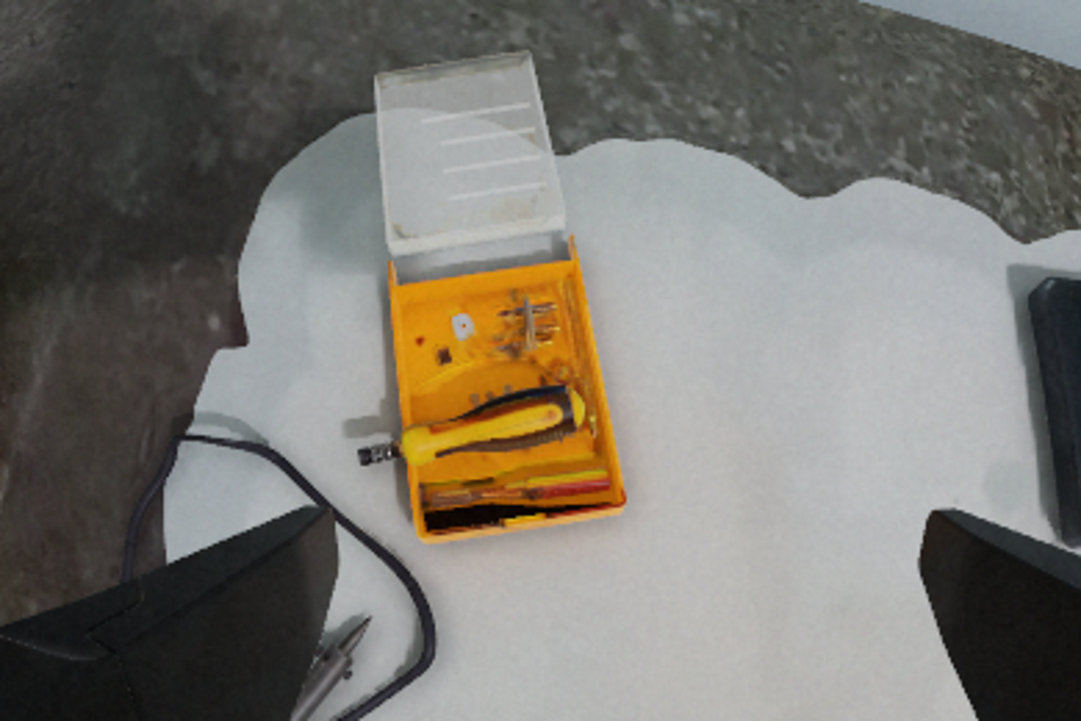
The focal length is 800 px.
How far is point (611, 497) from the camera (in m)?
0.335
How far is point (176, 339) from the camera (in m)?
0.357
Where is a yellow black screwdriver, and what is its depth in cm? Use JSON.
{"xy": [525, 417], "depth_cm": 31.3}
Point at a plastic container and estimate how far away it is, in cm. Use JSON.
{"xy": [469, 367], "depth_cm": 35.4}
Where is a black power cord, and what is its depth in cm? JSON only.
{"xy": [131, 547], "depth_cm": 31.5}
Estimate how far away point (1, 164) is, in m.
0.395
